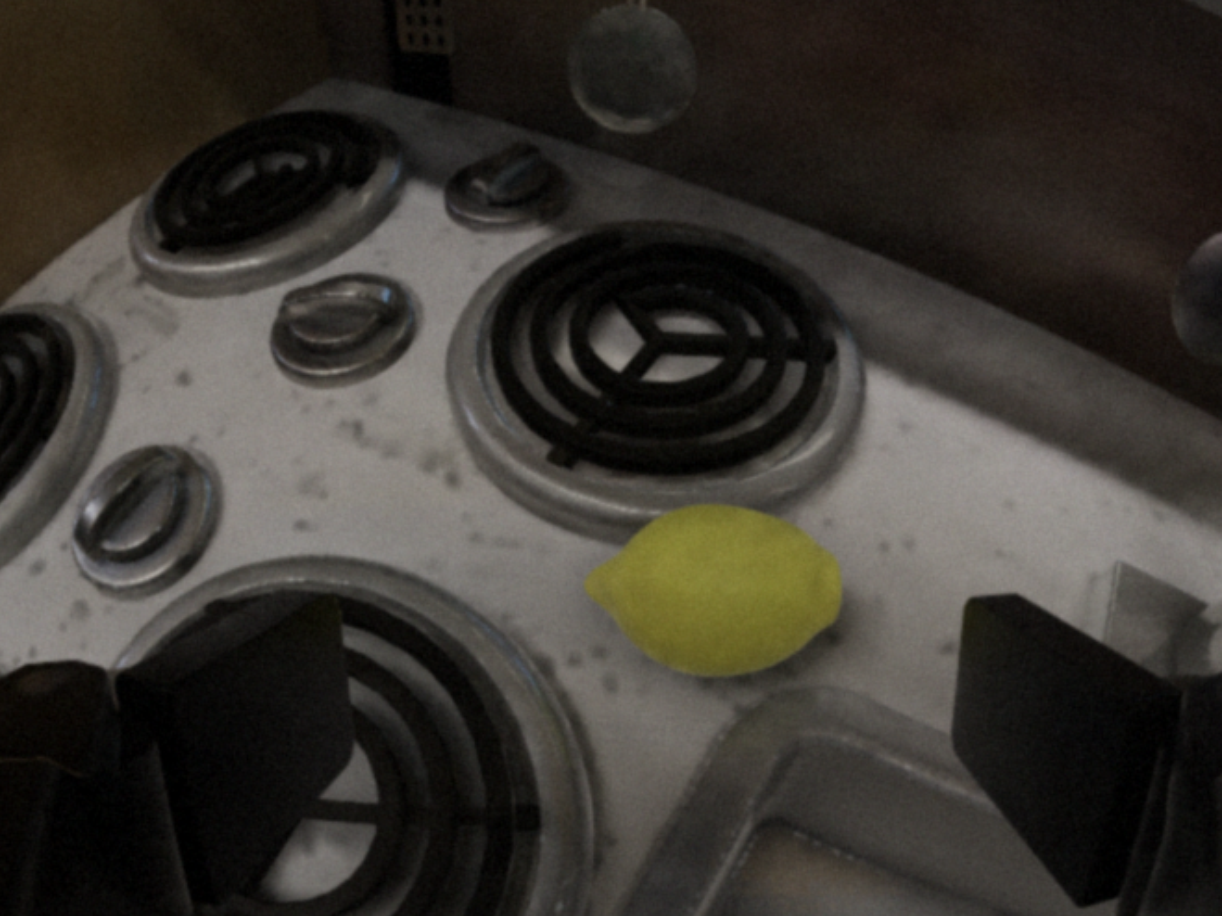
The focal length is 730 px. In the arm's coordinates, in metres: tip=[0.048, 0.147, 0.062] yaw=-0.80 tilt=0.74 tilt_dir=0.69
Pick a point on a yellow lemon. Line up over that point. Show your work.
Yellow lemon: pixel (672, 609)
Going straight down, the gripper lands at: (633, 766)
Offset right in the picture ≈ 0.007 m
Offset up in the picture ≈ 0.027 m
Picture right, in the arm's axes = (cos(yaw), sin(yaw)) = (cos(-0.80), sin(-0.80)) = (0.697, -0.717)
Picture up, in the arm's axes = (-sin(yaw), cos(yaw)) = (0.717, 0.697)
Move = offset right × picture right + offset up × picture up = 0.007 × (0.697, -0.717) + 0.027 × (0.717, 0.697) = (0.024, 0.014) m
Target = tip + move = (0.048, 0.147) + (0.024, 0.014) = (0.072, 0.161) m
Length of the move = √(0.024² + 0.014²) = 0.028 m
Lined up before the move (within 0.02 m)? 0.028 ≥ 0.02, so no
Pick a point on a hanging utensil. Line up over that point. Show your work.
Hanging utensil: pixel (623, 60)
Going straight down, the gripper lands at: (633, 766)
Offset right in the picture ≈ -0.012 m
Offset up in the picture ≈ 0.189 m
Picture right, in the arm's axes = (cos(yaw), sin(yaw)) = (cos(-0.80), sin(-0.80)) = (0.697, -0.717)
Picture up, in the arm's axes = (-sin(yaw), cos(yaw)) = (0.717, 0.697)
Move = offset right × picture right + offset up × picture up = -0.012 × (0.697, -0.717) + 0.189 × (0.717, 0.697) = (0.127, 0.140) m
Target = tip + move = (0.048, 0.147) + (0.127, 0.140) = (0.175, 0.287) m
Length of the move = √(0.127² + 0.140²) = 0.189 m
Lined up before the move (within 0.02 m)? 0.189 ≥ 0.02, so no
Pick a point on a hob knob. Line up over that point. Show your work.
Hob knob: pixel (340, 303)
Going straight down, the gripper lands at: (633, 766)
Offset right in the picture ≈ -0.101 m
Offset up in the picture ≈ 0.133 m
Picture right, in the arm's axes = (cos(yaw), sin(yaw)) = (cos(-0.80), sin(-0.80)) = (0.697, -0.717)
Picture up, in the arm's axes = (-sin(yaw), cos(yaw)) = (0.717, 0.697)
Move = offset right × picture right + offset up × picture up = -0.101 × (0.697, -0.717) + 0.133 × (0.717, 0.697) = (0.025, 0.165) m
Target = tip + move = (0.048, 0.147) + (0.025, 0.165) = (0.073, 0.312) m
Length of the move = √(0.025² + 0.165²) = 0.167 m
Lined up before the move (within 0.02 m)? 0.167 ≥ 0.02, so no
